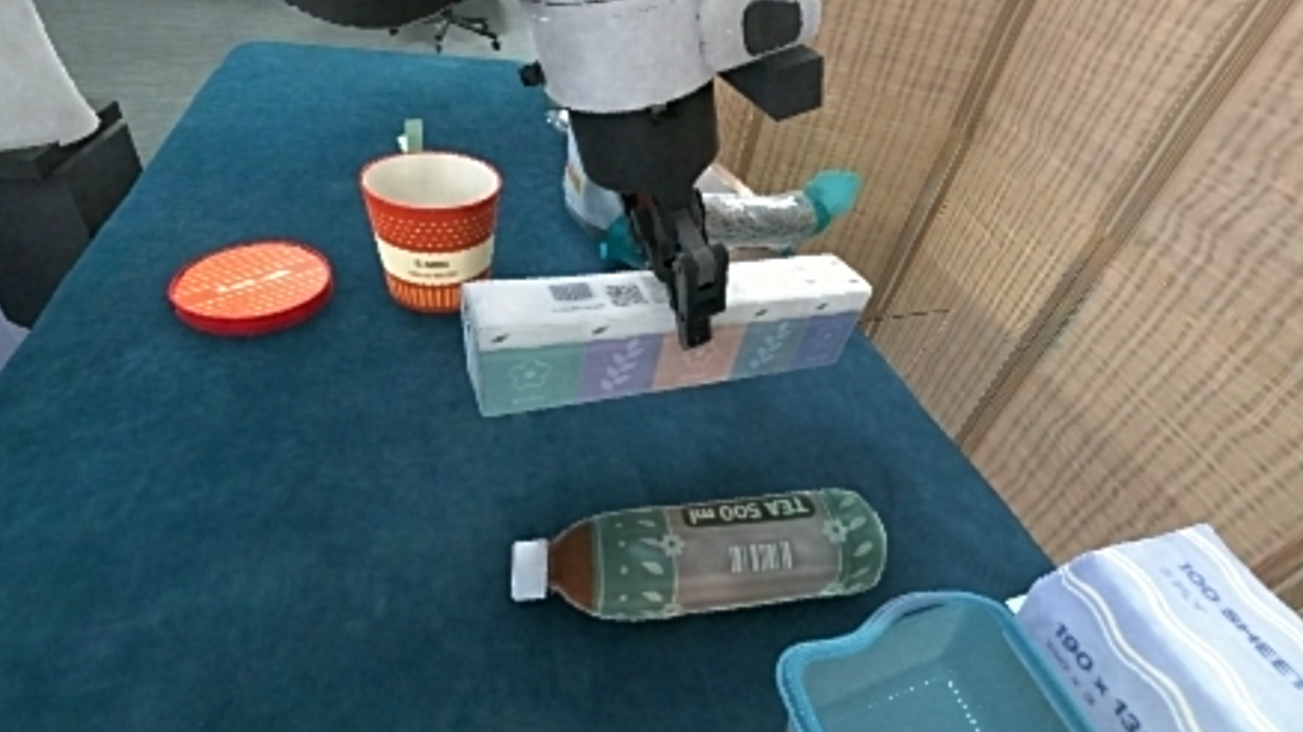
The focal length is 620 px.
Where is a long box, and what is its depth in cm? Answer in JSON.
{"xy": [533, 346], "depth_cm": 35.4}
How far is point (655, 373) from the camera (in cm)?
40.8
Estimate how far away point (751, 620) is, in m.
0.38
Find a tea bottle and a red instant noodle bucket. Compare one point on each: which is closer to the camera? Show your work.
Tea bottle: pixel (777, 546), depth ≈ 36.6 cm
Red instant noodle bucket: pixel (441, 215), depth ≈ 49.5 cm
Depths: 36.6 < 49.5
Closer to the camera: tea bottle
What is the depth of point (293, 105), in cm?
86.0
